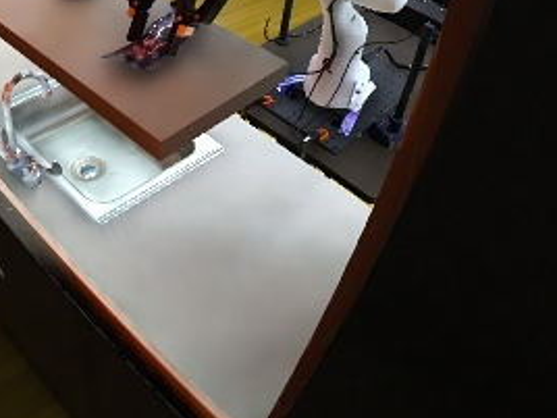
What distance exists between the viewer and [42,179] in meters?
1.09

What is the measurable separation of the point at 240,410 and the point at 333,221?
46.7 centimetres

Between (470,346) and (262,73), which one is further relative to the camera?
(262,73)

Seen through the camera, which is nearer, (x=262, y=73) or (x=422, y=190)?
(x=422, y=190)

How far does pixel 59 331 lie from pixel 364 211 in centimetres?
70.3

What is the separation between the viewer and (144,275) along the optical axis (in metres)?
0.99

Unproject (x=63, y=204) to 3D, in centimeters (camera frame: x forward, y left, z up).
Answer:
(106.1, 43.0, 0.5)

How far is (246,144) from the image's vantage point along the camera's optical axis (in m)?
1.29

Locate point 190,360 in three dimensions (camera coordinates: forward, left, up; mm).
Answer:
(897, 139, -253)

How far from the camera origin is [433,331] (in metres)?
0.38

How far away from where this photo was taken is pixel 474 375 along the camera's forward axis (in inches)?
14.47

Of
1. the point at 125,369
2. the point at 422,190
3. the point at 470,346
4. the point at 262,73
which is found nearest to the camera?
the point at 422,190

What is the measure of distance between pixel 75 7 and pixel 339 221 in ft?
2.36

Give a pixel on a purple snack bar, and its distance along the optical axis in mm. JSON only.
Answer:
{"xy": [136, 55], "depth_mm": 555}

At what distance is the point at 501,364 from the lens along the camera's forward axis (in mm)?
347

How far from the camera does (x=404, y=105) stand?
4.526 ft

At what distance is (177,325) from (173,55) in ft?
1.69

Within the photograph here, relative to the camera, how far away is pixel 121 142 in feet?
4.51
